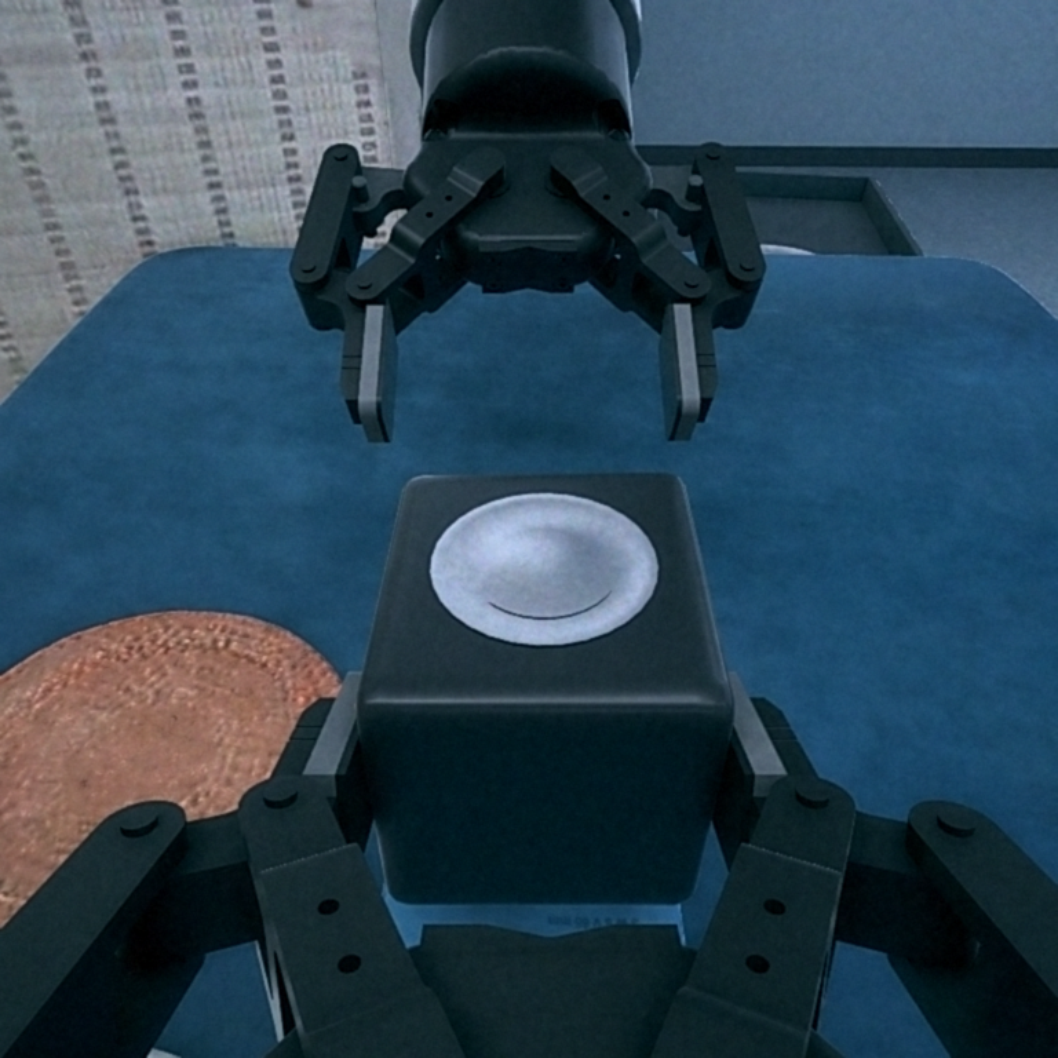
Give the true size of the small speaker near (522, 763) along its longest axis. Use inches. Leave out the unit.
3.3

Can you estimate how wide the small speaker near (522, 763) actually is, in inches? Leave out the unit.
2.3

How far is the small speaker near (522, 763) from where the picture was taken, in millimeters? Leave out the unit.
136

